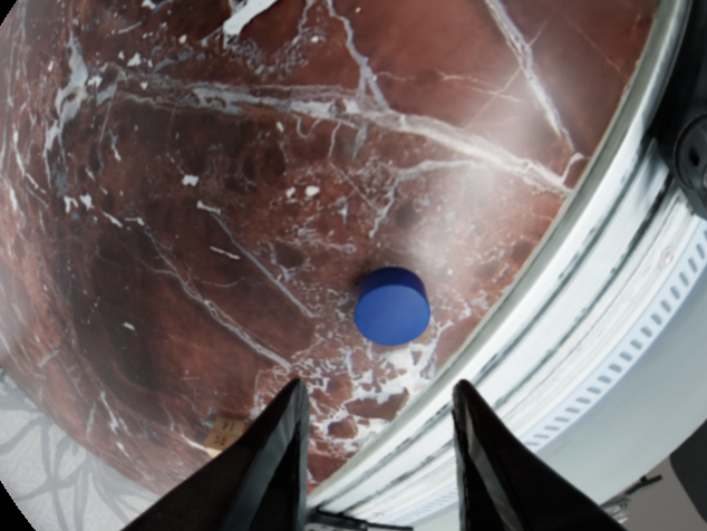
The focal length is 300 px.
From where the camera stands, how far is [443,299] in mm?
129

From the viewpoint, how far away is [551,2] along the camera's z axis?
2.67 inches

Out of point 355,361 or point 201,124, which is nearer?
point 201,124

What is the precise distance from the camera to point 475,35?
81mm

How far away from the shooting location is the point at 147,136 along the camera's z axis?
0.107 meters

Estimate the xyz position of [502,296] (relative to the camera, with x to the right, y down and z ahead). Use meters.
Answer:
(0.067, 0.015, 0.126)

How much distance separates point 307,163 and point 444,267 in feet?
0.227

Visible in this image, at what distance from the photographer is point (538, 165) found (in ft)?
0.326

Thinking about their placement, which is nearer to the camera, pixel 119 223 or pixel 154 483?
pixel 119 223

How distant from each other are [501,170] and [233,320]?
0.462ft

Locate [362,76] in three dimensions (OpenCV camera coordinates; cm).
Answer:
(0.2, -6.6, 9.3)

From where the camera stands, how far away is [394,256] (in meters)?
0.122

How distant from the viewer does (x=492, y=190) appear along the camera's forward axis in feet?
0.349

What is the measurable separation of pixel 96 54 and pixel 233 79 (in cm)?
9.3

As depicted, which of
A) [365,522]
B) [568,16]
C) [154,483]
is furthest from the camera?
[154,483]

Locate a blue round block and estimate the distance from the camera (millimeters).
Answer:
(385, 310), 117 millimeters

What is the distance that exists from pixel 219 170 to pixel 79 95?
0.350 feet

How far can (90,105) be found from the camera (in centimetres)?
10.0
